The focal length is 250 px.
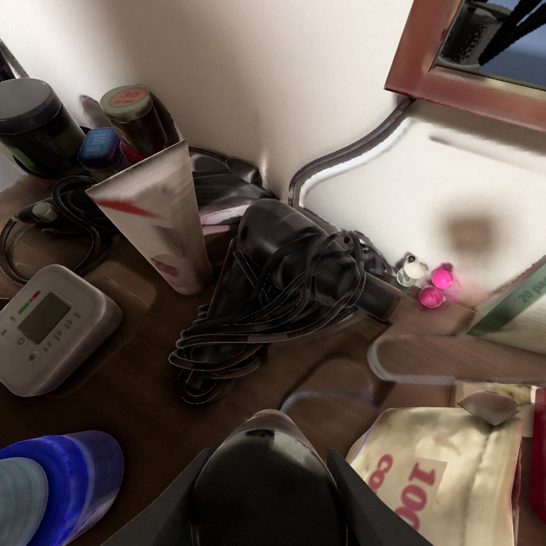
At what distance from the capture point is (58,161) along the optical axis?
0.31 metres

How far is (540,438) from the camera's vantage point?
0.21 m

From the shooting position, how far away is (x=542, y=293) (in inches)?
7.94

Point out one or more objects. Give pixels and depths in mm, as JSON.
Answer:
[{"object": "white blood pressure monitor", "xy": [39, 313], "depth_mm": 245}, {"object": "blue jar", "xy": [111, 471], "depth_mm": 202}, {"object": "black hair dryer", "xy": [279, 243], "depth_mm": 234}]

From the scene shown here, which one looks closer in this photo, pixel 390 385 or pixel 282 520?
pixel 282 520

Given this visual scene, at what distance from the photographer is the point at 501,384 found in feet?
0.77

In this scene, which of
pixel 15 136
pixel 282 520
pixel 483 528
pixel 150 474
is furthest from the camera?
pixel 15 136

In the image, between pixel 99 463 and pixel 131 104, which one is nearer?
pixel 99 463

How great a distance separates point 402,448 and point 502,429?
0.06 meters

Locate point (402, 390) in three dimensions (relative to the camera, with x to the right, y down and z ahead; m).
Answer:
(0.128, 0.117, 0.247)

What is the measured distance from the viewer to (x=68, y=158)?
1.047 ft

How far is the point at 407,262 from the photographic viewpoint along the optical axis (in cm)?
27.9

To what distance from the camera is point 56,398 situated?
0.24 metres

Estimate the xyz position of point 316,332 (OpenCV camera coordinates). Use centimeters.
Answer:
(4.8, 6.5, 27.4)

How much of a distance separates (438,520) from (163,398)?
0.23 metres

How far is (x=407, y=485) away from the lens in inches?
5.44

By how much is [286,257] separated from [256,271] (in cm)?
3.6

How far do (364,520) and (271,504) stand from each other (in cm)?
2.5
